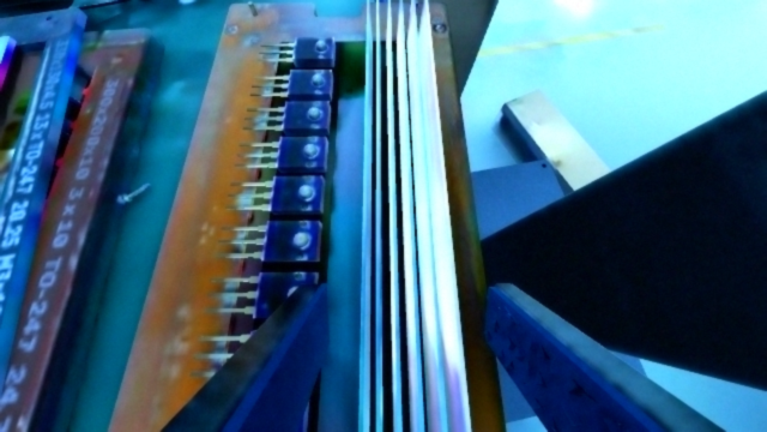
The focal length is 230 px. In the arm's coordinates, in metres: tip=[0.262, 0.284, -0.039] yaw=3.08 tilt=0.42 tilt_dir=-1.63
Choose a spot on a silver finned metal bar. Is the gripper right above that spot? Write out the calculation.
Silver finned metal bar: at (360, 196)
Where the gripper would land: (402, 309)
Gap right in the image ≈ -0.018 m
Gap up in the image ≈ 0.047 m
Image right, in the arm's axes = (cos(yaw), sin(yaw)) = (cos(3.08), sin(3.08)) = (-0.998, 0.062)
Image up, in the arm's axes = (-sin(yaw), cos(yaw)) = (-0.062, -0.998)
Move = gap right * image right + gap up * image up = -0.018 * (-0.998, 0.062) + 0.047 * (-0.062, -0.998) = (0.015, -0.048) m
Goal = tip + move = (0.262, 0.284) + (0.015, -0.048) = (0.277, 0.236) m
Distance to move = sqrt(0.015^2 + (-0.048)^2) = 0.050 m
Lined up (within 0.02 m)? 0.050 >= 0.02, so no
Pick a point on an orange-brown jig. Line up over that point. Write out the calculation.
Orange-brown jig: at (224, 113)
Where the gripper would land: (402, 309)
Gap right in the image ≈ -0.088 m
Gap up in the image ≈ 0.092 m
Image right, in the arm's axes = (cos(yaw), sin(yaw)) = (cos(3.08), sin(3.08)) = (-0.998, 0.062)
Image up, in the arm's axes = (-sin(yaw), cos(yaw)) = (-0.062, -0.998)
Move = gap right * image right + gap up * image up = -0.088 * (-0.998, 0.062) + 0.092 * (-0.062, -0.998) = (0.082, -0.097) m
Goal = tip + move = (0.262, 0.284) + (0.082, -0.097) = (0.344, 0.187) m
Distance to move = sqrt(0.082^2 + (-0.097)^2) = 0.127 m
Already lined up (within 0.02 m)? 0.127 >= 0.02, so no
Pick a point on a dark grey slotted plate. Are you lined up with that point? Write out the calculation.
Dark grey slotted plate: at (65, 30)
Where the gripper would land: (402, 309)
Gap right in the image ≈ -0.216 m
Gap up in the image ≈ 0.167 m
Image right, in the arm's axes = (cos(yaw), sin(yaw)) = (cos(3.08), sin(3.08)) = (-0.998, 0.062)
Image up, in the arm's axes = (-sin(yaw), cos(yaw)) = (-0.062, -0.998)
Move = gap right * image right + gap up * image up = -0.216 * (-0.998, 0.062) + 0.167 * (-0.062, -0.998) = (0.205, -0.180) m
Goal = tip + move = (0.262, 0.284) + (0.205, -0.180) = (0.467, 0.104) m
Distance to move = sqrt(0.205^2 + (-0.180)^2) = 0.273 m
Lined up (within 0.02 m)? 0.273 >= 0.02, so no
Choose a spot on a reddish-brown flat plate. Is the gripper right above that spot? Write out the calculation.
Reddish-brown flat plate: at (36, 391)
Where the gripper would land: (402, 309)
Gap right in the image ≈ -0.148 m
Gap up in the image ≈ -0.033 m
Image right, in the arm's axes = (cos(yaw), sin(yaw)) = (cos(3.08), sin(3.08)) = (-0.998, 0.062)
Image up, in the arm's axes = (-sin(yaw), cos(yaw)) = (-0.062, -0.998)
Move = gap right * image right + gap up * image up = -0.148 * (-0.998, 0.062) + (-0.033) * (-0.062, -0.998) = (0.150, 0.024) m
Goal = tip + move = (0.262, 0.284) + (0.150, 0.024) = (0.412, 0.308) m
Distance to move = sqrt(0.150^2 + 0.024^2) = 0.152 m
Lined up (within 0.02 m)? 0.152 >= 0.02, so no
